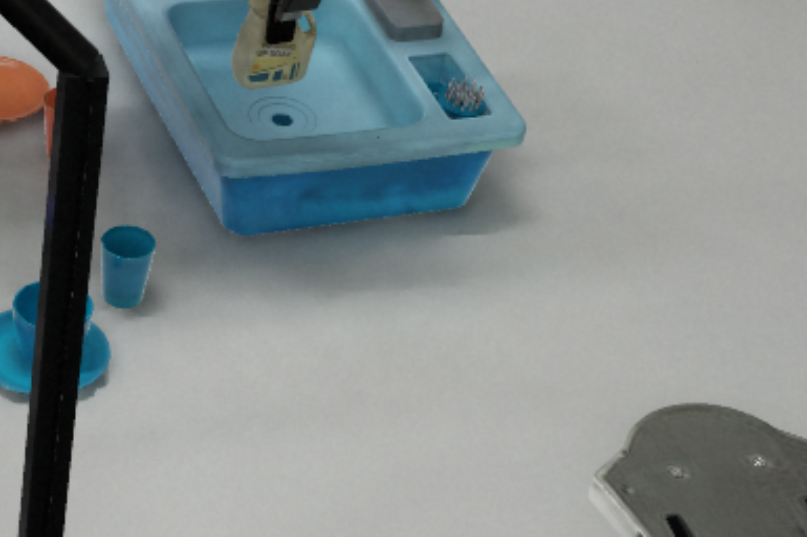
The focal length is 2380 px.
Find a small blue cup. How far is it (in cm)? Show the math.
Location: (126, 256)
Edge pixels: (127, 224), (127, 308)
Apparent size = 308 - 224 = 84 px
True size ~ 6.3 cm
Depth = focal length * true size / apparent size = 2380 * 6.3 / 84 = 178.5 cm
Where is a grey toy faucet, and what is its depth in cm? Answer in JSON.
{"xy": [395, 5], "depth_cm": 202.0}
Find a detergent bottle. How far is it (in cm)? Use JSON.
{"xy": [267, 59], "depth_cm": 180.7}
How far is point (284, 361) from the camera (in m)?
1.800
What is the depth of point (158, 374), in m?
1.764
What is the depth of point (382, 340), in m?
1.840
